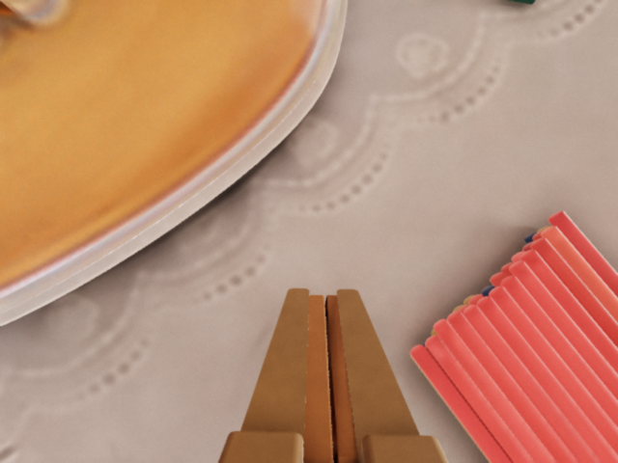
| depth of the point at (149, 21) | 8 centimetres |
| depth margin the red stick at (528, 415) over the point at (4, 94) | 2 centimetres |
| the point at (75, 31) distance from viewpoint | 8 centimetres |
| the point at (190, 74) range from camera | 8 centimetres |
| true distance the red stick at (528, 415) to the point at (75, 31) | 16 centimetres |
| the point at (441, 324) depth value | 10 centimetres |
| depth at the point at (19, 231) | 8 centimetres |
